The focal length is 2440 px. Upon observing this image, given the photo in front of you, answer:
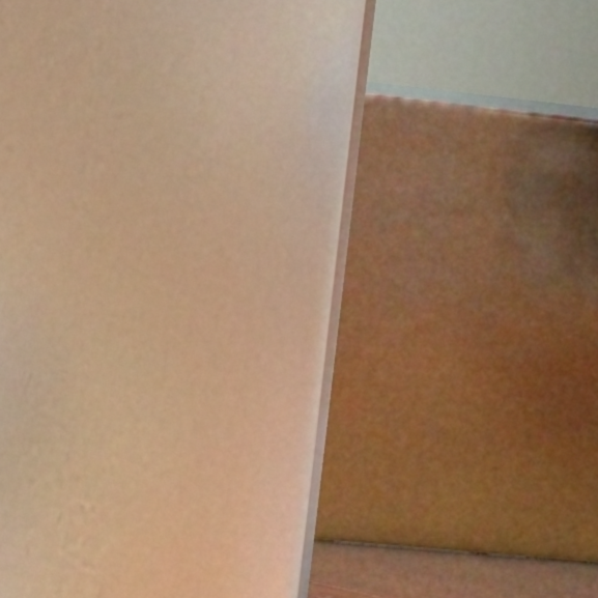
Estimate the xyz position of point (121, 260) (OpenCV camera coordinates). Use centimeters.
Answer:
(-11.6, -2.5, 160.5)

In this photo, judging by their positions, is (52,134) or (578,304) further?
(578,304)

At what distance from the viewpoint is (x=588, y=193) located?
246.9 cm

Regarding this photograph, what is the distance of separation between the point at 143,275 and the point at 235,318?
8.2 cm

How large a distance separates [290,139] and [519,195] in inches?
38.26

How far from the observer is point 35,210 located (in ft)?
5.422

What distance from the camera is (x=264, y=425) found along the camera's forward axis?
1.533 meters

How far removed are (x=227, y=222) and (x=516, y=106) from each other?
93.2 centimetres

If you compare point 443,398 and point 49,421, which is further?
point 443,398

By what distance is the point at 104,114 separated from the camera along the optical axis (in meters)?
1.613

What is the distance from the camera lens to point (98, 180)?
5.304 ft

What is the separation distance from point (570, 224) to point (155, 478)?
984 mm

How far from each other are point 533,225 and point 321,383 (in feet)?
3.298

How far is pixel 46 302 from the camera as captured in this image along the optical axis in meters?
1.648

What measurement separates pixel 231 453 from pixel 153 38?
27.3cm

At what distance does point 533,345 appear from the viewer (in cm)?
253.0

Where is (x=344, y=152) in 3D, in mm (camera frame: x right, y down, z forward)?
(28, -89, 1492)

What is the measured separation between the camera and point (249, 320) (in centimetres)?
154.0

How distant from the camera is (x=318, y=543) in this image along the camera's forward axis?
2583mm

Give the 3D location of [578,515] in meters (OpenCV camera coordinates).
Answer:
(0.301, 0.233, 2.618)
